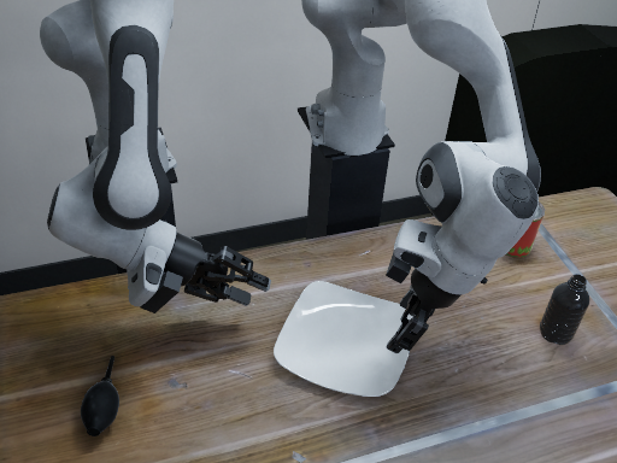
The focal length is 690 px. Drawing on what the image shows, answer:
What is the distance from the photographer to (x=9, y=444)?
1.00 meters

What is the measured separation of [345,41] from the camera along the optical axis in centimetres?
138.7

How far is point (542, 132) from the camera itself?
243.7 centimetres

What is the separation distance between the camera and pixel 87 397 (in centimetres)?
100.7

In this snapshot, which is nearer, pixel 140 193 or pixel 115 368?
pixel 140 193

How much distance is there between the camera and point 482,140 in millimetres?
2369

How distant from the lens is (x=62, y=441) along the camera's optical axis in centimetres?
100.6

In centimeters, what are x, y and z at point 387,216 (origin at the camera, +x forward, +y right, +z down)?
(270.5, 30.8, -5.9)

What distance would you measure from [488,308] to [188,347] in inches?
20.88

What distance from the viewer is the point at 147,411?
1050 millimetres

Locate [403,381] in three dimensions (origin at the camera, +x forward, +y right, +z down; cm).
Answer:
(111.1, 15.2, 24.0)

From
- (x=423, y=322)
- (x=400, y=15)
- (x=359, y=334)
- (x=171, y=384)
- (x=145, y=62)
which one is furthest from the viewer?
(x=400, y=15)

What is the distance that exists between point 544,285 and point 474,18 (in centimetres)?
56.4

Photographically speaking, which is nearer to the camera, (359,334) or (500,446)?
(500,446)

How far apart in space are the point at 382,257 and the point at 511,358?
305 millimetres

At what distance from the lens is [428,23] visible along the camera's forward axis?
939mm

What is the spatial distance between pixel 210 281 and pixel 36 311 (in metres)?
0.33
